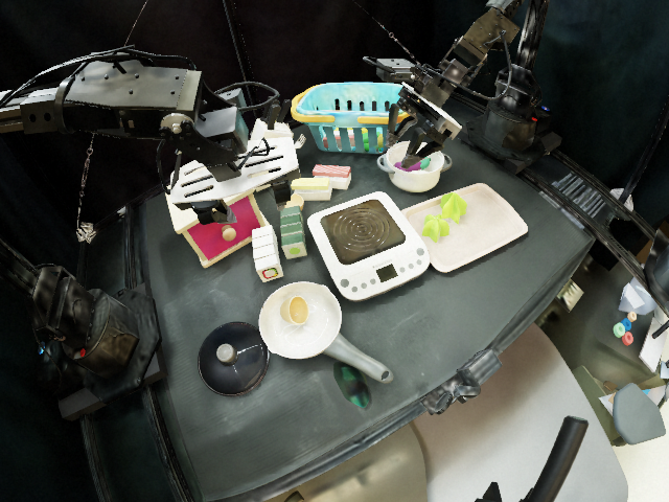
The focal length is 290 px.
By my estimate, the white pan at x=322, y=335 is 407 millimetres from the camera.
The estimated depth of the white induction cooker at x=375, y=242 from the camera is 457 millimetres.
From the viewpoint of this photo, the black round toy pot lid at x=218, y=365 is 379 millimetres away.
The depth at the surface at x=493, y=268 is 439 millimetres.
The distance from the blue basket at x=349, y=119 to the white induction cooker at x=375, y=242 is 273 millimetres.
By my estimate, the blue basket at x=349, y=119 is 557 millimetres from the camera.
In the real scene, the black round toy pot lid at x=218, y=365 and the white pan at x=322, y=335 are separated by 158 millimetres, point to point.
